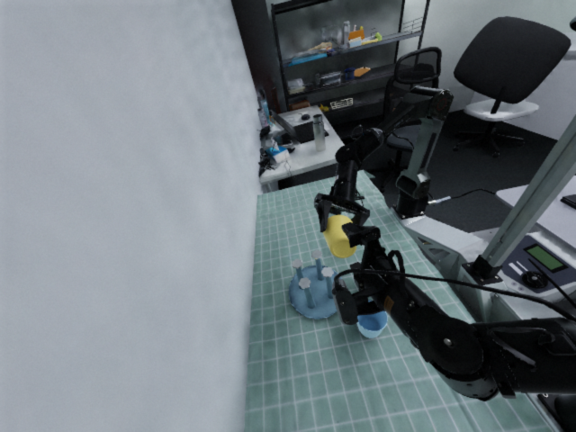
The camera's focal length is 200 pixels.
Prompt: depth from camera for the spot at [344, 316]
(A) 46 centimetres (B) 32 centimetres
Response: B

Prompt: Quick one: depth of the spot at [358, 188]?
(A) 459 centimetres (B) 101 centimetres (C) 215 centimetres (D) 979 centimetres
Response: B

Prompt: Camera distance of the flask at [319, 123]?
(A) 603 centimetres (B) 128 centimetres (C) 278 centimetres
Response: B

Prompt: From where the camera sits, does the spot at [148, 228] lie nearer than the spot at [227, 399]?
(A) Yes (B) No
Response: A

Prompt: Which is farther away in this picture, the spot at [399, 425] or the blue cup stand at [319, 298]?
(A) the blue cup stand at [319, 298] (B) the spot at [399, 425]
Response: A

